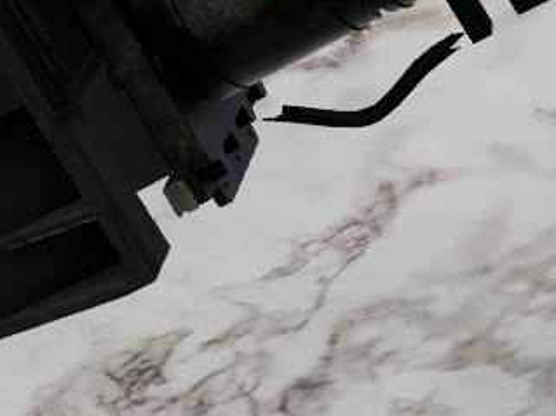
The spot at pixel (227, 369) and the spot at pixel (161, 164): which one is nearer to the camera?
the spot at pixel (161, 164)
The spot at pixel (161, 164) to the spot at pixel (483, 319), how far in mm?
approx. 214mm
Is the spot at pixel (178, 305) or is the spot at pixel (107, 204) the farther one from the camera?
the spot at pixel (178, 305)
